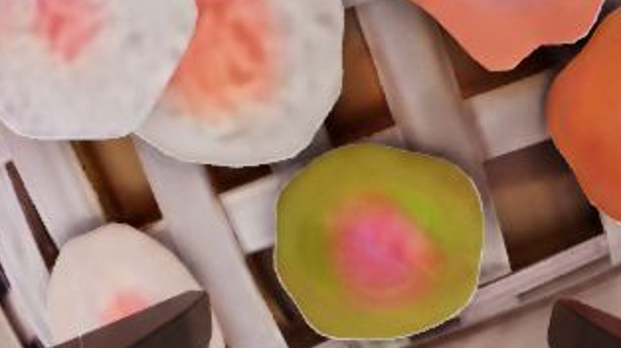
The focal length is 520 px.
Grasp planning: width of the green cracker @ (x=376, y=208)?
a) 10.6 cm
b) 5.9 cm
b)
